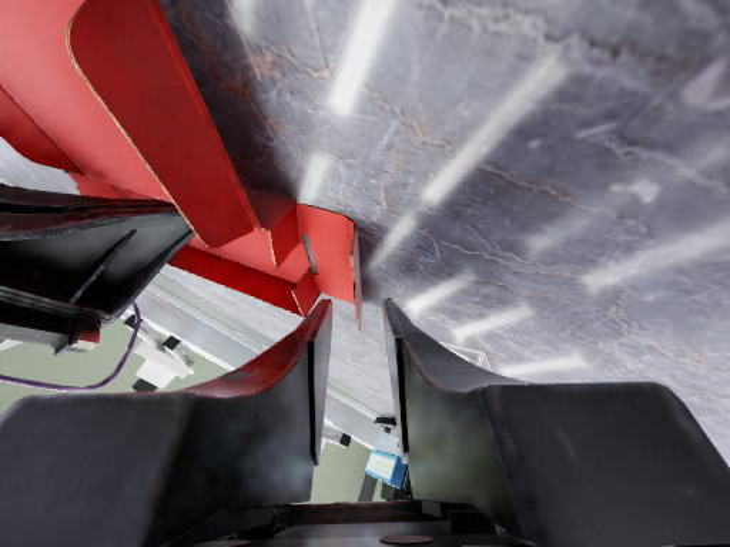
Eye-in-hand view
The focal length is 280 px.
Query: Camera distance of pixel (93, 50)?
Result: 5.7 centimetres
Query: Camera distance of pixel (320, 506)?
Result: 8.8 centimetres
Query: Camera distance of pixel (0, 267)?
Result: 12.9 centimetres
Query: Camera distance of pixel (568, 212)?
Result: 8.7 centimetres
